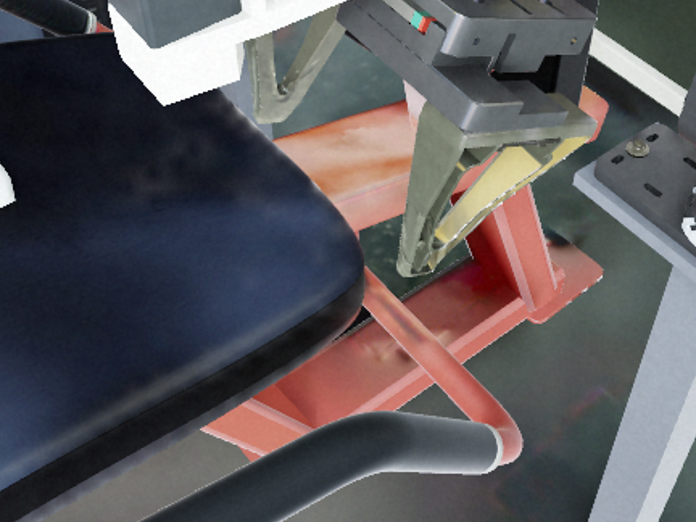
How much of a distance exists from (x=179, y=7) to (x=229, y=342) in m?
0.409

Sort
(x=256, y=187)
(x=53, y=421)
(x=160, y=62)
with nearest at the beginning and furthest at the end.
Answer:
(x=160, y=62)
(x=53, y=421)
(x=256, y=187)

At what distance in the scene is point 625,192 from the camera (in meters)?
0.736

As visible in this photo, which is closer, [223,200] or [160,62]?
[160,62]

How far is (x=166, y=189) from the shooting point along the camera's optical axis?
768 millimetres

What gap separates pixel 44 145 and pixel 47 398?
0.241m

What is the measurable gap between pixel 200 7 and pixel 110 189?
489 millimetres

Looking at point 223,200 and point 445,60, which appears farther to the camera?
point 223,200

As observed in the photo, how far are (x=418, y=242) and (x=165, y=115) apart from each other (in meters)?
0.529

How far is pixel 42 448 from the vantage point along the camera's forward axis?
0.591m

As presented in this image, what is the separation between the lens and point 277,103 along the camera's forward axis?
1.367 ft

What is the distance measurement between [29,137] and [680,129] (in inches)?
18.09

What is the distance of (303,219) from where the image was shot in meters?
0.775

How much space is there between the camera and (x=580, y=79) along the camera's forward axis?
41.34 inches

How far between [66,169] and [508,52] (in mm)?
511

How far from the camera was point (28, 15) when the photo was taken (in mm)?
981

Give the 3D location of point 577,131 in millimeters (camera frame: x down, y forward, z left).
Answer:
(-41, 335, -72)

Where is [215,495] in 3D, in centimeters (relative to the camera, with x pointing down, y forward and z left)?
(12.1, 55.7, 6.9)

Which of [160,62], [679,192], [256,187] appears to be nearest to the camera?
[160,62]

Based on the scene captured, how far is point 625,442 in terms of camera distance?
3.053 feet

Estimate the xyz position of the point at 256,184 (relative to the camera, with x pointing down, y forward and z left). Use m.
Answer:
(-0.057, 0.795, 0.068)

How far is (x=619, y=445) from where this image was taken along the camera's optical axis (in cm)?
94.2

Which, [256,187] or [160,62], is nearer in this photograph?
[160,62]
